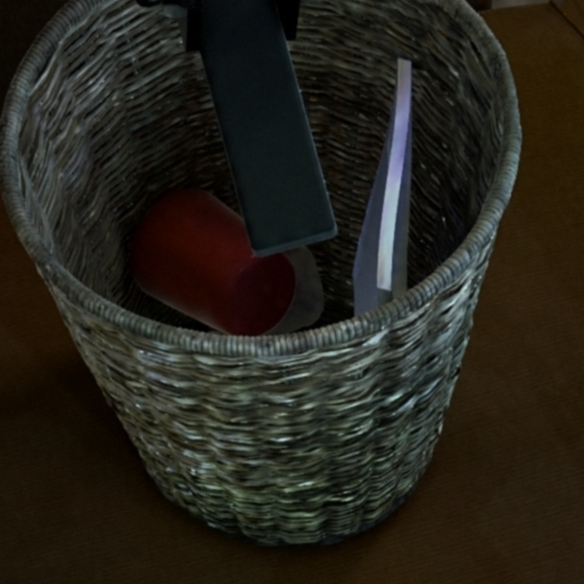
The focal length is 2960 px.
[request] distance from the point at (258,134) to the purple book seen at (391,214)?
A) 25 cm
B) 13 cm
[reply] B
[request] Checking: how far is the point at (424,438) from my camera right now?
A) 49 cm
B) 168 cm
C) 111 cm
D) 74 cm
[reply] B
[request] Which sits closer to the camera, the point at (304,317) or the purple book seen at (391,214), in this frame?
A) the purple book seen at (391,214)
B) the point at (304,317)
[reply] A
